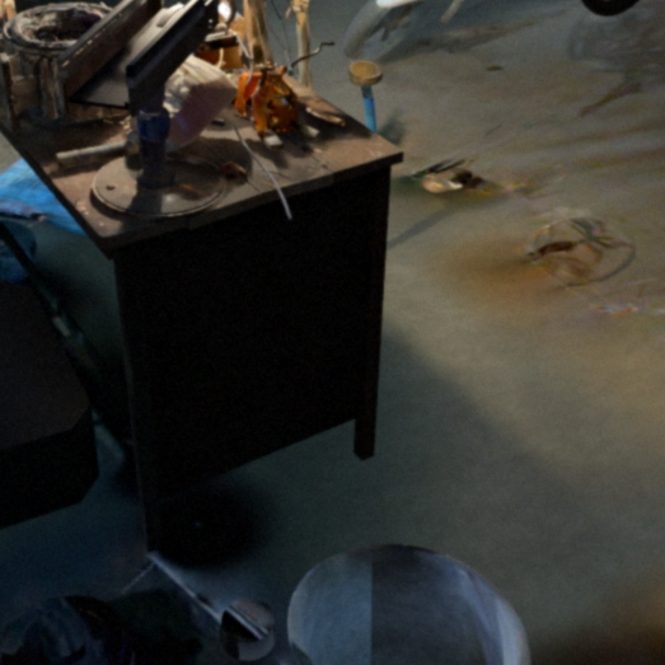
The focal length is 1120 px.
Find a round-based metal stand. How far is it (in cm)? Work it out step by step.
Location: (127, 192)
Edge pixels: (91, 185), (227, 185)
Size in the image = 227 - 91 = 136 px
Physical size: about 24.6 cm
Depth = focal length * physical size / size in the image = 1120 * 24.6 / 136 = 202.6 cm
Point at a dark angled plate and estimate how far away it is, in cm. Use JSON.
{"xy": [134, 48], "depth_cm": 194.0}
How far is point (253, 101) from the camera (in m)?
2.24
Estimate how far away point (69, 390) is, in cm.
239.9
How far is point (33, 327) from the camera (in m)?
2.59
